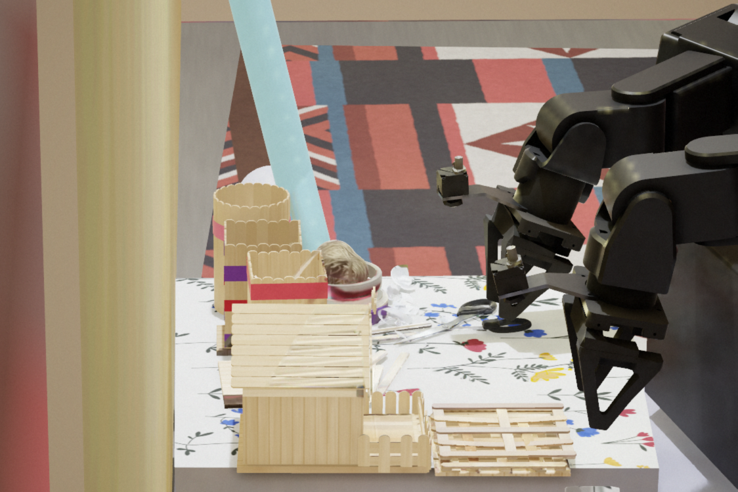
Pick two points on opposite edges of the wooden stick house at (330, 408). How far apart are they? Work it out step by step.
Physical size ≈ 14.1 cm
Edges: (322, 304), (335, 472)
Size in the image = √((335 − 322)² + (472 − 304)²) = 169 px
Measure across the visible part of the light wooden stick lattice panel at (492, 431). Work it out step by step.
Physical size ≈ 11.3 cm
Edges: (436, 431), (569, 431)
Size in the image = 569 − 436 = 133 px
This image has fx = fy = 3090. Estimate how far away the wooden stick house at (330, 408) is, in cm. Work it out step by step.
Depth = focal length × physical size / size in the image = 3090 × 14.1 / 169 = 257.8 cm
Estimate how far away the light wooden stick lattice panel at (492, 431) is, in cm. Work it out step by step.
Depth = focal length × physical size / size in the image = 3090 × 11.3 / 133 = 262.5 cm
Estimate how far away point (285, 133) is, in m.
3.002
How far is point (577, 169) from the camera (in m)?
2.803
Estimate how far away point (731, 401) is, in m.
2.926
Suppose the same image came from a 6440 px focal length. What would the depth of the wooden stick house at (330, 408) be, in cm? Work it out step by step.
Depth = focal length × physical size / size in the image = 6440 × 14.1 / 169 = 537.3 cm
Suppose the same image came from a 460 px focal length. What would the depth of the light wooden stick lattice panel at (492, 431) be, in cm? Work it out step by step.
Depth = focal length × physical size / size in the image = 460 × 11.3 / 133 = 39.1 cm
